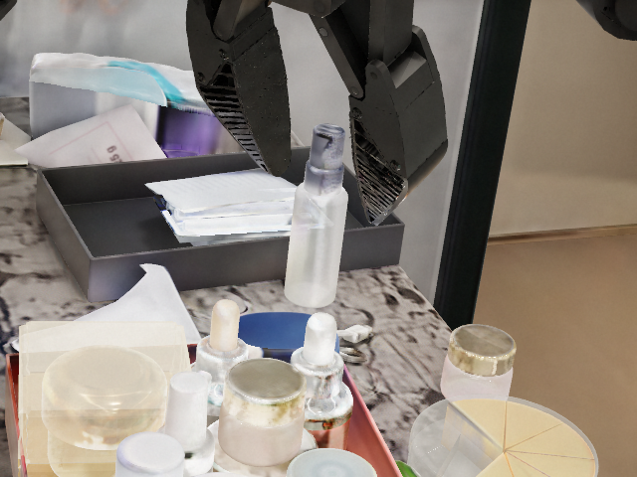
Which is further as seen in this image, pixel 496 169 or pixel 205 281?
pixel 496 169

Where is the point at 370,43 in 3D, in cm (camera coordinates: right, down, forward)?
(1.8, -6.9, 51.0)

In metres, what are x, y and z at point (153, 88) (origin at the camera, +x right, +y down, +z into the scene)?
(-0.109, -0.099, 0.953)

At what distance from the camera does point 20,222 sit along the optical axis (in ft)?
2.834

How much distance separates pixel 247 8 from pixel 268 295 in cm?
29.1

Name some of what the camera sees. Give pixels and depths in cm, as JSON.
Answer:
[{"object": "translucent spray bottle", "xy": [308, 281], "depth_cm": 80.0}]

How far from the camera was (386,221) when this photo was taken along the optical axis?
0.871m

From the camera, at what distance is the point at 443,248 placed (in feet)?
4.051

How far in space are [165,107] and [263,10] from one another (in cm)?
38.9

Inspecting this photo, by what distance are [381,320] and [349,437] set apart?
5.34 inches

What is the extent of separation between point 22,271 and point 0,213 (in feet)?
0.240

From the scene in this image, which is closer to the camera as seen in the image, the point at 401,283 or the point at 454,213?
the point at 401,283

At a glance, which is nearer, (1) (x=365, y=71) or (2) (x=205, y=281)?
(1) (x=365, y=71)

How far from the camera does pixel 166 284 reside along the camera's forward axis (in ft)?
2.552

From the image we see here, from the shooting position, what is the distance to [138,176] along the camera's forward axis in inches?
35.25

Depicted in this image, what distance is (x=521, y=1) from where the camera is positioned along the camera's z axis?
113.2 cm

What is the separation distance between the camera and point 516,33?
3.755ft

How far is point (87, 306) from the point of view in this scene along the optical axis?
78.6 centimetres
